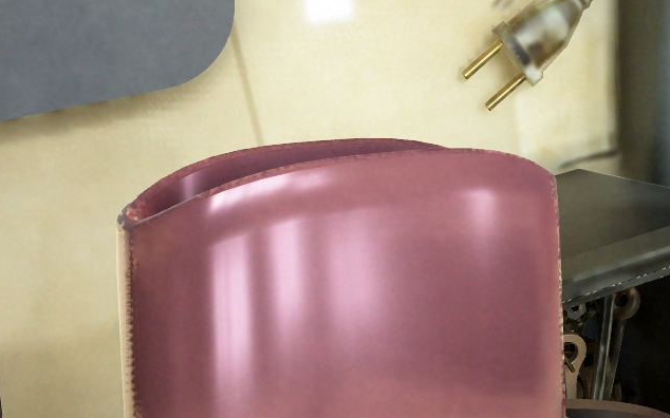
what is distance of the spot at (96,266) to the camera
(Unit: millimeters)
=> around 359 millimeters
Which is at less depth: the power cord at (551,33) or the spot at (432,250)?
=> the spot at (432,250)
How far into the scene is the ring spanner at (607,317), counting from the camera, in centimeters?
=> around 41.8 centimeters
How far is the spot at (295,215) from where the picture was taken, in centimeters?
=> around 6.2 centimeters
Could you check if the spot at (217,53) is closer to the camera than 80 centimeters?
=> yes
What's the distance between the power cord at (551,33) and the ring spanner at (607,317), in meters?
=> around 0.139 meters
